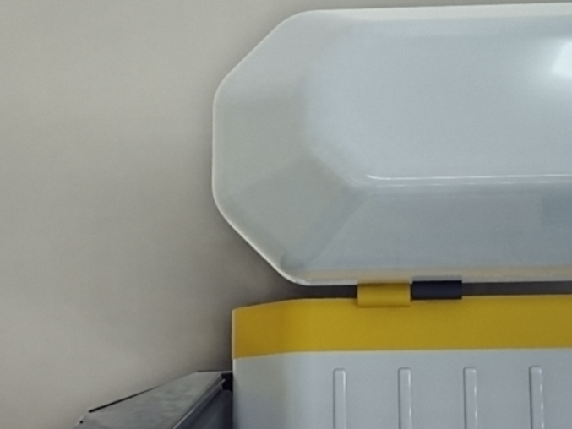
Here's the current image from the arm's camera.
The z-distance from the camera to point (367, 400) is 90 millimetres.
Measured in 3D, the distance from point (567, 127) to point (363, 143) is 14 millimetres.
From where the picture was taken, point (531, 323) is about 90 millimetres away.
